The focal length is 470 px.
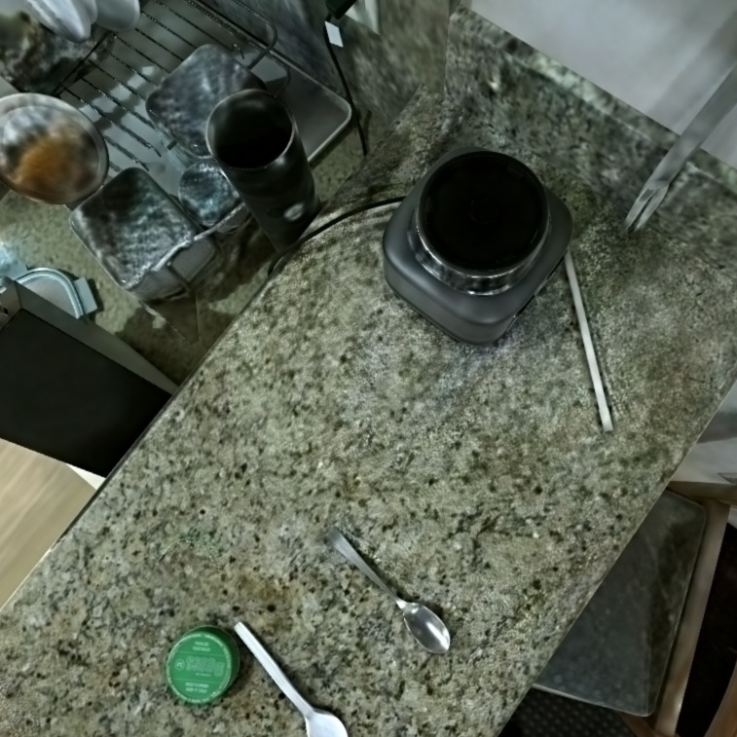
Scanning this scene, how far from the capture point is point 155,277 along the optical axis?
0.627 m

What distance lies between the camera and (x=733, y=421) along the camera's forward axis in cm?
79.4

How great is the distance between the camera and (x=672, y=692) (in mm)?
737

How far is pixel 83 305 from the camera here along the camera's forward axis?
0.708 metres

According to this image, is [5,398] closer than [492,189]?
No

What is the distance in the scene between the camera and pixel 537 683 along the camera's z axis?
29.69 inches

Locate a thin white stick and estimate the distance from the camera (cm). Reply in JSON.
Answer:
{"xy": [572, 280], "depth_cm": 53.3}

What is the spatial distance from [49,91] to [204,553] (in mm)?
723

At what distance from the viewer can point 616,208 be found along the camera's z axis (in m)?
0.552

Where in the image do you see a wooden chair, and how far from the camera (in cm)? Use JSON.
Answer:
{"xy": [613, 635], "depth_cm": 73.0}

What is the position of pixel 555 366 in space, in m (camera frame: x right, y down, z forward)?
(0.210, -0.001, 0.519)

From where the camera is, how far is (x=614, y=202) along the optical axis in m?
0.548

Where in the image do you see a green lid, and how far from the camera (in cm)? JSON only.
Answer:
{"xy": [189, 673], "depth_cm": 47.3}

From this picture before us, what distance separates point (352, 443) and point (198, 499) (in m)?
0.182

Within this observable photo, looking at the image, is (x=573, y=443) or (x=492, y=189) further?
(x=573, y=443)

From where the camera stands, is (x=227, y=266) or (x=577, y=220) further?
(x=227, y=266)

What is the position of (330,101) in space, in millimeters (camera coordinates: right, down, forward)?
(-54, -394, 746)

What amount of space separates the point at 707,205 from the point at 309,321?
1.411ft

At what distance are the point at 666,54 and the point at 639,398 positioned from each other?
1.035 ft

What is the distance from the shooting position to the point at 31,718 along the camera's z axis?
19.48 inches
